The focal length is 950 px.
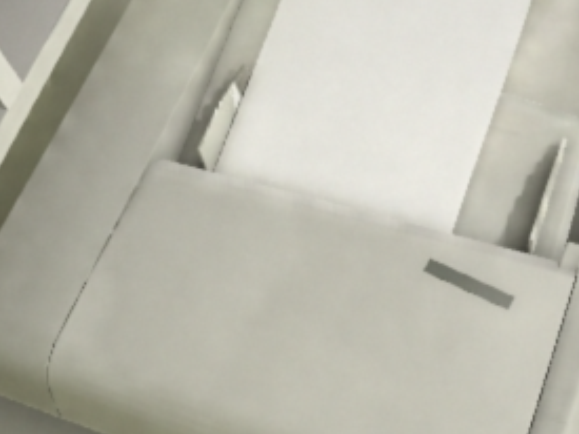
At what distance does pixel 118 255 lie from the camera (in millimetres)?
735

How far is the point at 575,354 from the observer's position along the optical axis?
25.39 inches

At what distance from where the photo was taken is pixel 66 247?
2.450 ft

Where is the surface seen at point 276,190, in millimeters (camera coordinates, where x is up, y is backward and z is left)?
(20, -761, 11)

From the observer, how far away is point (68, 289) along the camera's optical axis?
726mm

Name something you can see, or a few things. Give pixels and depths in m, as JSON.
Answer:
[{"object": "document feeder", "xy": [323, 357], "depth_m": 0.666}]

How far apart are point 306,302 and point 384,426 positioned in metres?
0.109

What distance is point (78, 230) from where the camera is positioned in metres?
0.753

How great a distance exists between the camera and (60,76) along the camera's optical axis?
106.9cm

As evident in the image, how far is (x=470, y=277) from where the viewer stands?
0.682 m

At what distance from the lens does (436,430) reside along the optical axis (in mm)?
628

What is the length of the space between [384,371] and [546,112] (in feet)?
0.861

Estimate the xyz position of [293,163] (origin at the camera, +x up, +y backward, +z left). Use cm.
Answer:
(4.4, -79.5, -0.3)
